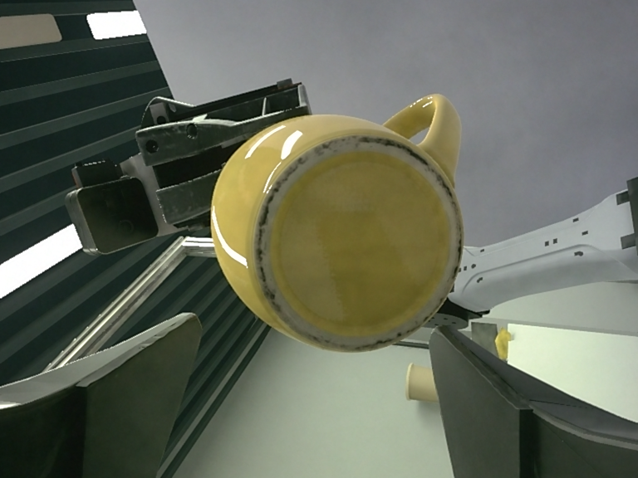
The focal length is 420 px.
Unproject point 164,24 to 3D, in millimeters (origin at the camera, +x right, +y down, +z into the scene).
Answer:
(-285, -395, 764)

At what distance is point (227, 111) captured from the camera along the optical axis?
0.238 metres

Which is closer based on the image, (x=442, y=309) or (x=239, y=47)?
(x=442, y=309)

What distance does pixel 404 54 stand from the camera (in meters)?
0.630

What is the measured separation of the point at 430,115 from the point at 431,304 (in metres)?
0.104

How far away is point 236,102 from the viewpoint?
0.800ft

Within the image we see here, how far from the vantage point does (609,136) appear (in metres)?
0.580

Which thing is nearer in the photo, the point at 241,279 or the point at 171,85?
the point at 241,279

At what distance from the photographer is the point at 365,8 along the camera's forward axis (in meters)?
0.615

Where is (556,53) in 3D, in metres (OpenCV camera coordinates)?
(0.316, -0.247, 0.552)

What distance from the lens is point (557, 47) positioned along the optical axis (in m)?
0.548

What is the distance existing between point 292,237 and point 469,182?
66.1 centimetres

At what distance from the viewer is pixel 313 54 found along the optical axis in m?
0.687

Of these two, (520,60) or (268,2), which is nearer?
(520,60)

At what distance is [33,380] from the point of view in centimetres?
8.6

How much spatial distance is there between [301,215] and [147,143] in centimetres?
17.0

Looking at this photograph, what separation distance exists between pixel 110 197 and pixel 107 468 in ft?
0.676
